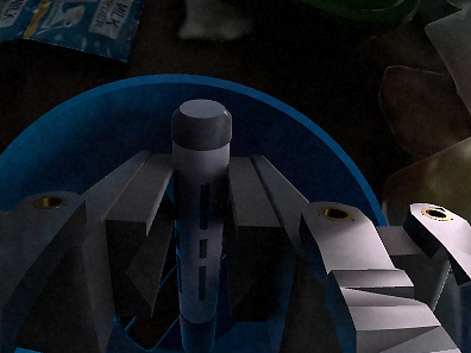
Could you estimate how far the marker at (199, 243) is from the camera?
Options: 11 centimetres | 21 centimetres
11 centimetres

